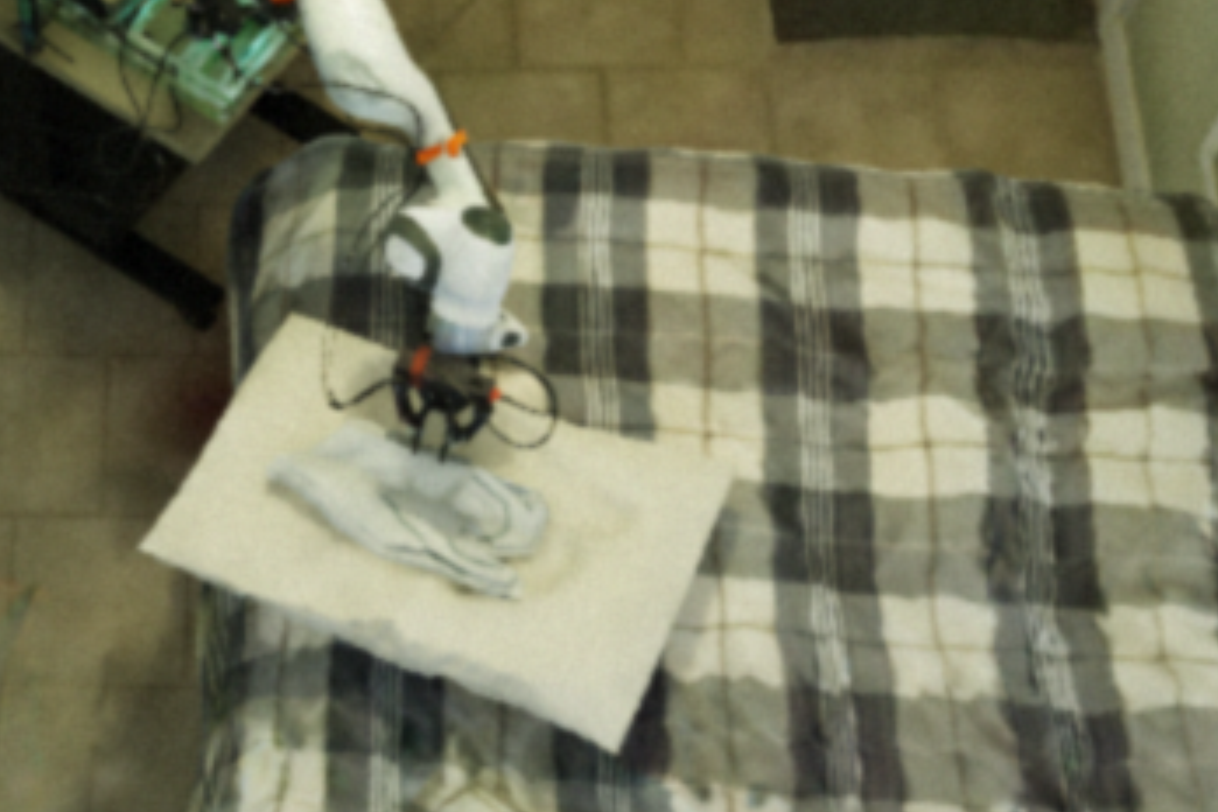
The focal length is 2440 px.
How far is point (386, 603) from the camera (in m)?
3.196
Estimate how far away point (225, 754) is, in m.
3.357
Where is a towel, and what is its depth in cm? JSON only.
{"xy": [467, 530], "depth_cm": 328.5}
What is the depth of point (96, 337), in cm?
429.9
